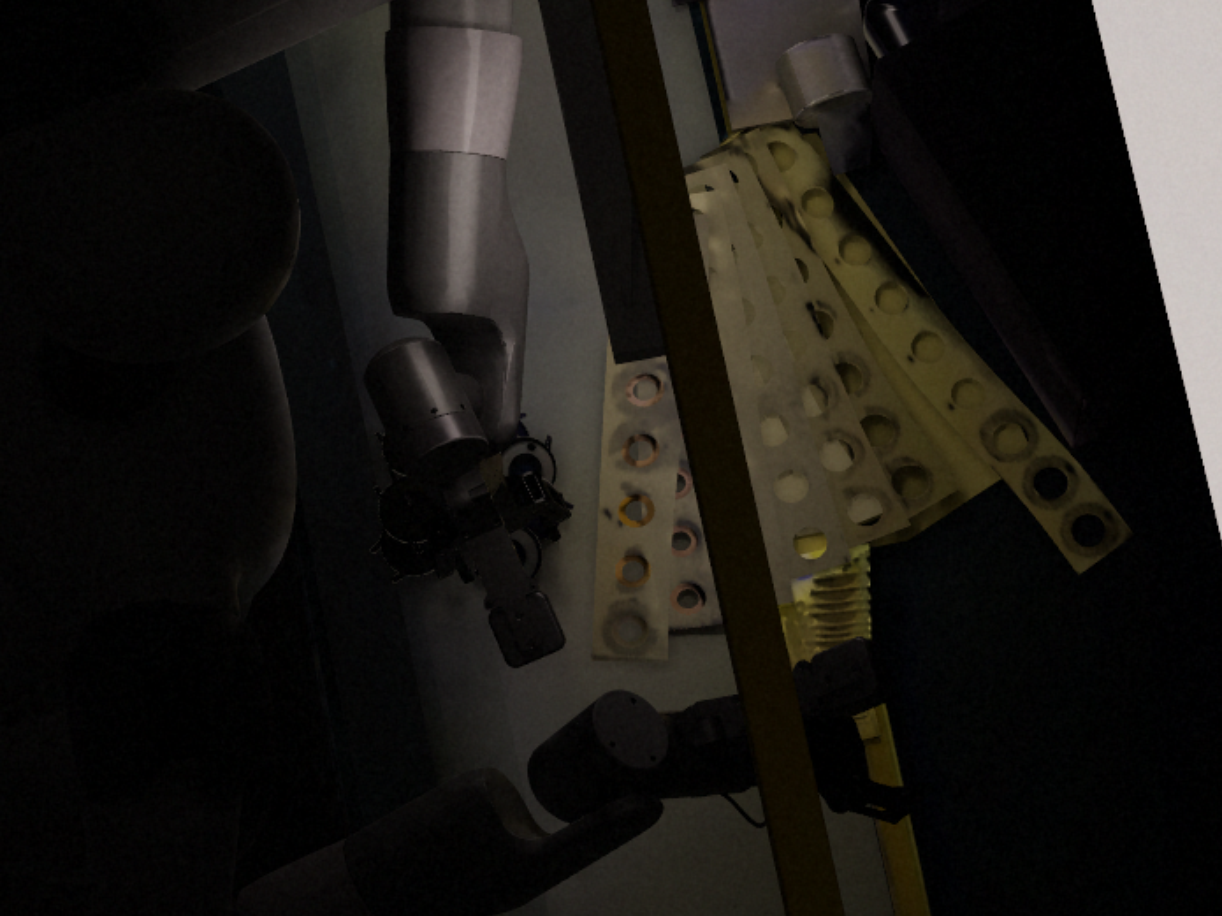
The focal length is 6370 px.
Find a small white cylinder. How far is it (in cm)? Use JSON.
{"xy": [836, 71], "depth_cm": 453.8}
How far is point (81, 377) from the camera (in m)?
3.90
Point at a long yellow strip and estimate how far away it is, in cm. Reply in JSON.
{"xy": [941, 385], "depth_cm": 453.7}
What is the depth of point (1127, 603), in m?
4.50
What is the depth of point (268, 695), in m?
3.91
